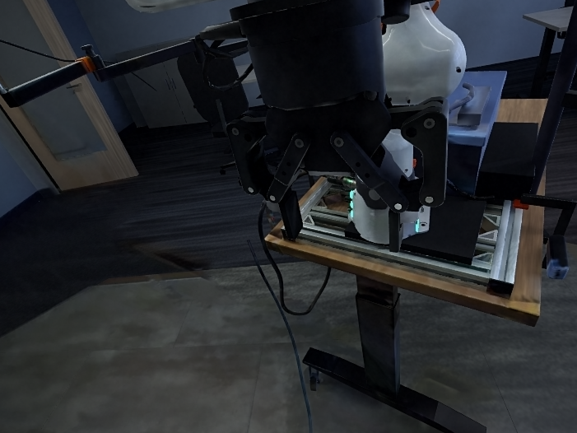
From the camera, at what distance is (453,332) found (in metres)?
1.345

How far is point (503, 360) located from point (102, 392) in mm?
1728

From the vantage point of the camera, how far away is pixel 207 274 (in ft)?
6.458

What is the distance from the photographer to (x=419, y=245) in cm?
64.3

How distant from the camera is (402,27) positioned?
46.5cm

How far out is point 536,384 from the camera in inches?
44.27

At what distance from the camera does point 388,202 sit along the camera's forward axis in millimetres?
202

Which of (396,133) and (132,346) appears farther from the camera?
(132,346)

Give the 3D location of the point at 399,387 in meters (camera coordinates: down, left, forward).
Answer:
(0.576, -0.376, 1.054)

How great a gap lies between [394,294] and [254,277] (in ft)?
4.000

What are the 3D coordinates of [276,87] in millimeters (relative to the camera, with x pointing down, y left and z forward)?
(-67, 6, 164)

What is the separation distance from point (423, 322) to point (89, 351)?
66.44 inches

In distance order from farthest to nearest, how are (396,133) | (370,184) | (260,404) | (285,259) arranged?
(285,259) > (260,404) > (396,133) > (370,184)

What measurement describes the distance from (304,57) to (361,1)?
3.4 centimetres

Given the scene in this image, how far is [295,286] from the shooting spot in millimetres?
1742

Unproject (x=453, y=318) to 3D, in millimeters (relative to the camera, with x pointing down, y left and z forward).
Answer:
(456, -743, 1396)

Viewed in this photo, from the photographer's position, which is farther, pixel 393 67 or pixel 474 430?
pixel 474 430

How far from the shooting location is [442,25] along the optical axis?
1.521 feet

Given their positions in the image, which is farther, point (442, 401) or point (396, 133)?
point (442, 401)

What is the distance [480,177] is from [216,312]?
1.427 metres

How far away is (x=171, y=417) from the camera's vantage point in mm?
1301

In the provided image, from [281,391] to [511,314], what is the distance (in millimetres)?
1007

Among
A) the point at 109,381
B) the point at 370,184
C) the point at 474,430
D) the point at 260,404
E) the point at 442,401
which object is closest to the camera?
the point at 370,184
